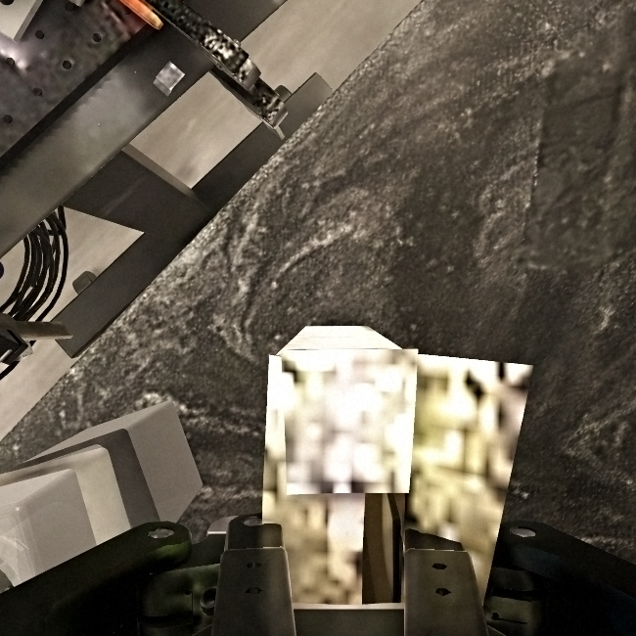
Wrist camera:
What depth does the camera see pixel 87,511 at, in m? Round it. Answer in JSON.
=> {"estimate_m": 0.19}
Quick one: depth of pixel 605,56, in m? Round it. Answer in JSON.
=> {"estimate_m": 0.30}
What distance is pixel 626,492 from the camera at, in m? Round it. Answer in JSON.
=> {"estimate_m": 0.30}
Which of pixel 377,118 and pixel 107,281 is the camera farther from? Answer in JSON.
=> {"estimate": "pixel 107,281"}
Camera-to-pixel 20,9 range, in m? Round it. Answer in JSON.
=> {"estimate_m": 0.41}
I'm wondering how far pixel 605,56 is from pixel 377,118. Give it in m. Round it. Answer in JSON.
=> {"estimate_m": 0.11}
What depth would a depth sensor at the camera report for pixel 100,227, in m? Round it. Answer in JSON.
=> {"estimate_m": 1.18}
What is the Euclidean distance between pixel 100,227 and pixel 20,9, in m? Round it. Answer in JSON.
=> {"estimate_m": 0.80}
